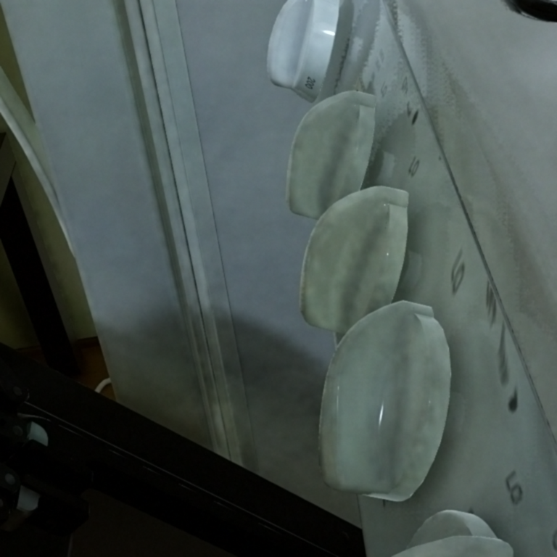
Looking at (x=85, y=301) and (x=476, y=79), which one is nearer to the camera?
(x=476, y=79)

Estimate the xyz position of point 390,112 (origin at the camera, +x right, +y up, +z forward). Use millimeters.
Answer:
(43, 64, 369)

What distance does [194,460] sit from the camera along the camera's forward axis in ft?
2.446

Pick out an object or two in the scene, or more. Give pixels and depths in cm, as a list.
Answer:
- knob (288, 46): 47.7 cm

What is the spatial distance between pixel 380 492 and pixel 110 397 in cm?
141.1

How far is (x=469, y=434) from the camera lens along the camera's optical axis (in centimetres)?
23.7

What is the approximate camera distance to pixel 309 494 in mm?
866

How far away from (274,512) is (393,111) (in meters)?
0.473

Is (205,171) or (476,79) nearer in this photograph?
(476,79)

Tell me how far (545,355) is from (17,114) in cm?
52.9

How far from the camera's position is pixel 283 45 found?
18.78 inches

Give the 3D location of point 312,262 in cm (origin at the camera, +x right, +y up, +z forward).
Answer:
(1.1, 0.5, 30.9)

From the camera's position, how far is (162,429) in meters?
0.746

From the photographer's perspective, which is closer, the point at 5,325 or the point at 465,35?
the point at 465,35

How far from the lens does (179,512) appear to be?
674 mm

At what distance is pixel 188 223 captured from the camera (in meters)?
0.701

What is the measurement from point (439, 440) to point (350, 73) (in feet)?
0.829

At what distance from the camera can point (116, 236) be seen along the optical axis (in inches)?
27.33
